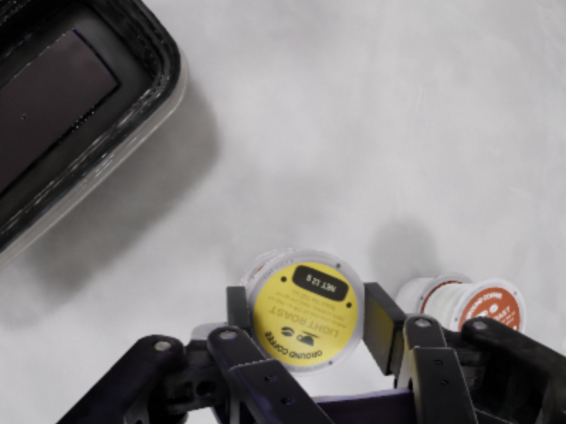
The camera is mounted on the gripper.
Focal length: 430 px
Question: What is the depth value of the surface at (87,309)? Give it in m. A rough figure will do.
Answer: around 0.26 meters

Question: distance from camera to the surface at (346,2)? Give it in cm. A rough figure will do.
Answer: around 29 centimeters

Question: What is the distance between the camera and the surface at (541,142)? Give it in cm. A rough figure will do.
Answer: around 31 centimeters

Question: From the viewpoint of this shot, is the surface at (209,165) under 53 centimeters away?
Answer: yes

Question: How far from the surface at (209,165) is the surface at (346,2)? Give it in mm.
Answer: around 163 millimeters

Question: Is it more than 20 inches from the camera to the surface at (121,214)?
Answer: no

